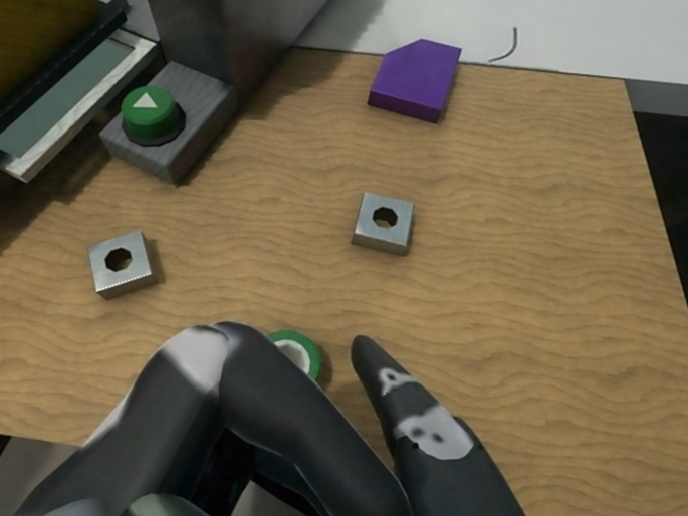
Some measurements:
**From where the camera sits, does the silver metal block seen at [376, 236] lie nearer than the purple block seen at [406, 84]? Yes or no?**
Yes

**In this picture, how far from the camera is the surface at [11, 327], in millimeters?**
Approx. 162 mm

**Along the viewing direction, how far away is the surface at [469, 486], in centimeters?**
Approx. 10.0 cm

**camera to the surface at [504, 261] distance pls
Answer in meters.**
Approx. 0.218 m

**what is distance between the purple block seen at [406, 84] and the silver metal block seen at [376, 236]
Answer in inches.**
Approx. 4.5 in

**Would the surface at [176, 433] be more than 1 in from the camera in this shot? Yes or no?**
Yes

